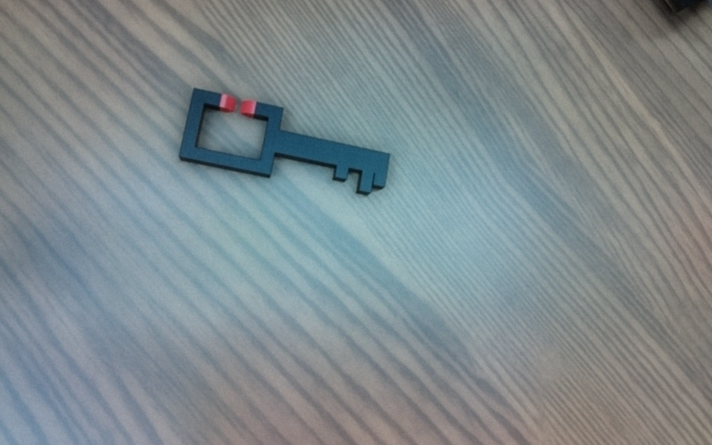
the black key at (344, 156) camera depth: 25.0 cm
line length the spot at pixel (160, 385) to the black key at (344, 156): 12.6 cm
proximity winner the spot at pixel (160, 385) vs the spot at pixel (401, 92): the spot at pixel (160, 385)
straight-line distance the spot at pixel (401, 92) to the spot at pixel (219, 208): 10.3 cm
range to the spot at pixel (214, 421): 23.3 cm
